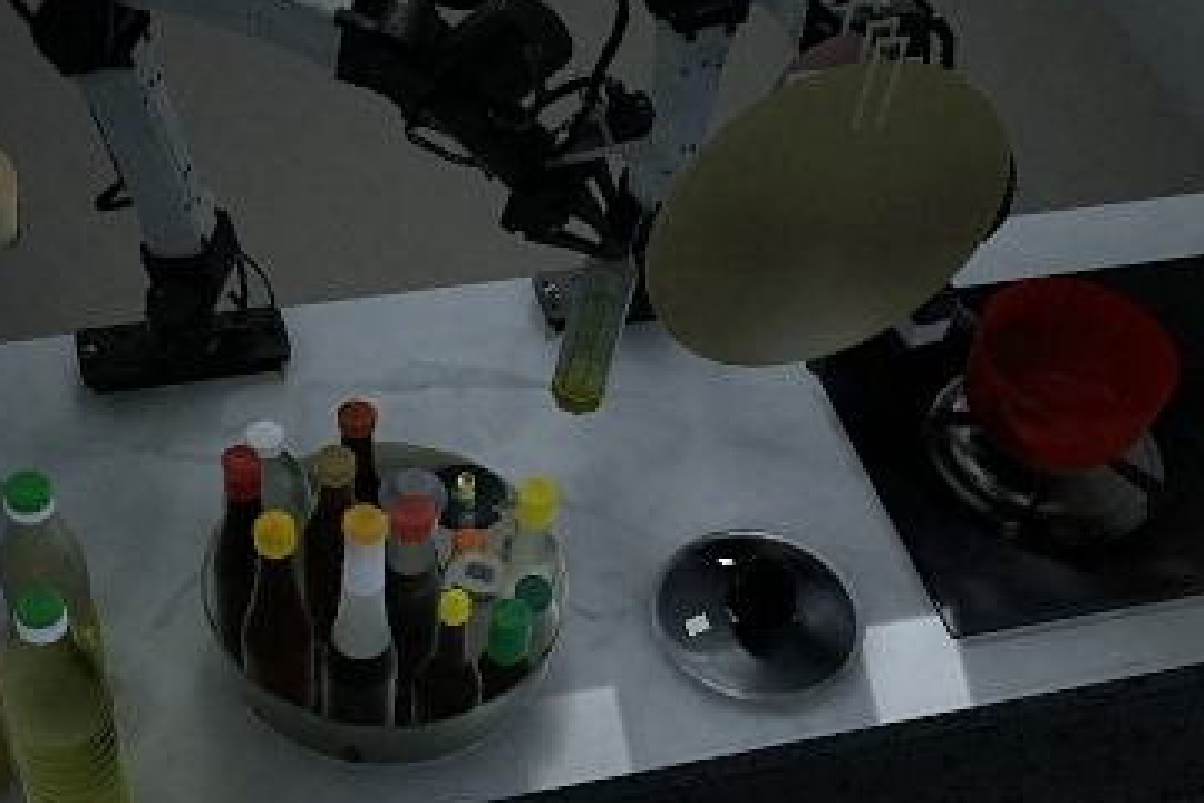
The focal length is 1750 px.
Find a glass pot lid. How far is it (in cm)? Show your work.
Position in the image: (784, 637)
Edge pixels: (653, 615), (862, 615)
Size in the image = 862 - 653 = 209 px
Real size ≈ 19.1 cm
Depth = focal length * real size / size in the image = 1750 * 19.1 / 209 = 159.9 cm
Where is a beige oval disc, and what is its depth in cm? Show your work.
Position in the image: (800, 252)
Edge pixels: (649, 300), (1003, 123)
Size in the image = sqrt((1003 - 649)^2 + (300 - 123)^2) = 396 px
Real size ≈ 22.2 cm
Depth = focal length * real size / size in the image = 1750 * 22.2 / 396 = 98.1 cm
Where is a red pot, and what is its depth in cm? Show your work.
Position in the image: (1045, 359)
Edge pixels: (963, 390), (1177, 353)
Size in the image = sqrt((1177 - 963)^2 + (390 - 353)^2) = 217 px
Real size ≈ 19.9 cm
Depth = focal length * real size / size in the image = 1750 * 19.9 / 217 = 160.5 cm
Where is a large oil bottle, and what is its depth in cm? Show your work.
Position in the image: (55, 697)
Edge pixels: (13, 736), (113, 712)
Size in the image = sqrt((113 - 13)^2 + (736 - 712)^2) = 103 px
Real size ≈ 7.1 cm
Depth = focal length * real size / size in the image = 1750 * 7.1 / 103 = 120.6 cm
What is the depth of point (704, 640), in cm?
154.1
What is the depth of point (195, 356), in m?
1.667
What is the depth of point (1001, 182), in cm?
103.3
